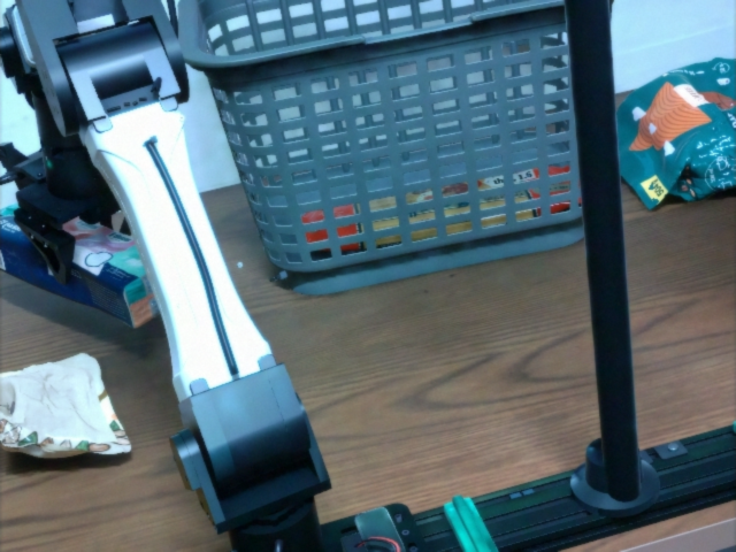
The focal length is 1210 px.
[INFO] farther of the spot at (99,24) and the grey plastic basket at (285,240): grey plastic basket at (285,240)
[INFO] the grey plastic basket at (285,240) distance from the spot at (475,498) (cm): 49.3
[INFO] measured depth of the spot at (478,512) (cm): 88.8
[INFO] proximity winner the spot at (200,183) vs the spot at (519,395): spot at (519,395)
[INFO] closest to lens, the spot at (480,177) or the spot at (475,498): spot at (475,498)
